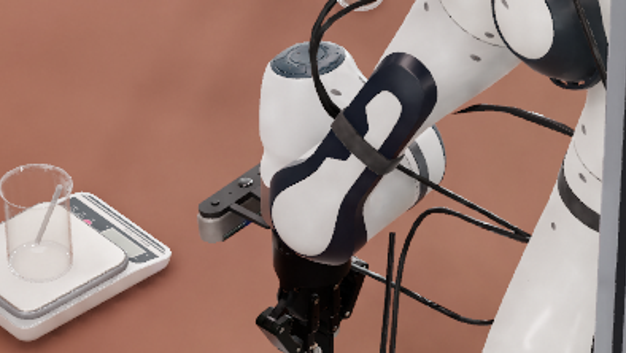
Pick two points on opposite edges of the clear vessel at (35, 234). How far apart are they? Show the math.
Real span ≈ 11.8 cm
Edge pixels: (35, 164), (35, 282)
Apparent span = 282 - 164 = 118 px
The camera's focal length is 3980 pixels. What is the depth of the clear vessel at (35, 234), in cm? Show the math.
Depth = focal length * real span / apparent span = 3980 * 11.8 / 118 = 398.0 cm
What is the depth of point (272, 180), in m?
3.537
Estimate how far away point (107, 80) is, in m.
4.327
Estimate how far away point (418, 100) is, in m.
3.393
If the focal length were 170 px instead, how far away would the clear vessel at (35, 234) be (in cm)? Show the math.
Depth = focal length * real span / apparent span = 170 * 11.8 / 118 = 17.0 cm
